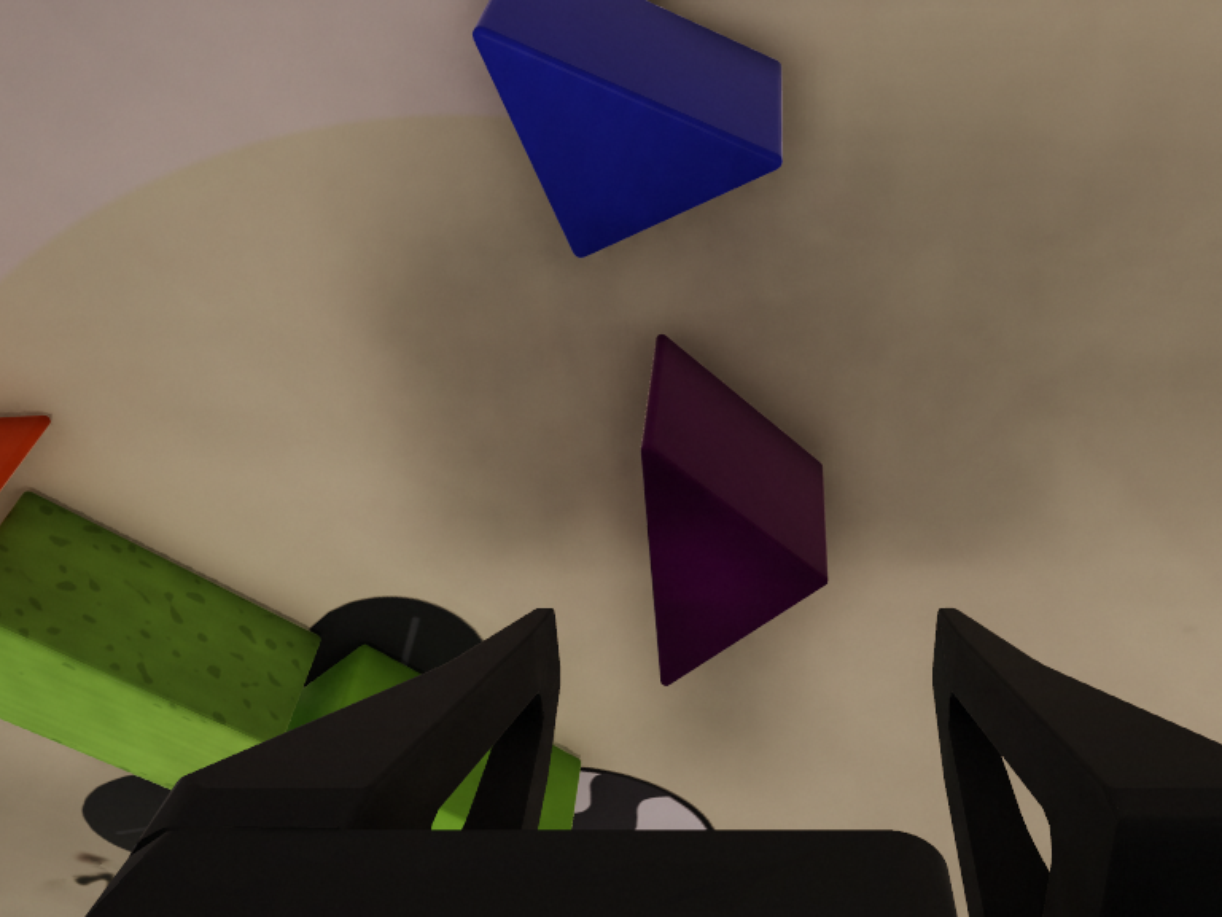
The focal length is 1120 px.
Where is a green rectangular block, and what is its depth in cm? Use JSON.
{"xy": [64, 675], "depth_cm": 19.4}
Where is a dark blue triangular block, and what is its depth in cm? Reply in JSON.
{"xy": [681, 105], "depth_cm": 12.5}
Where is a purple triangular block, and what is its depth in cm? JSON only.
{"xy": [739, 538], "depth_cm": 16.9}
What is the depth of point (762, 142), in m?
0.128
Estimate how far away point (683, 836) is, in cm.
9.5
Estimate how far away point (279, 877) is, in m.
0.092
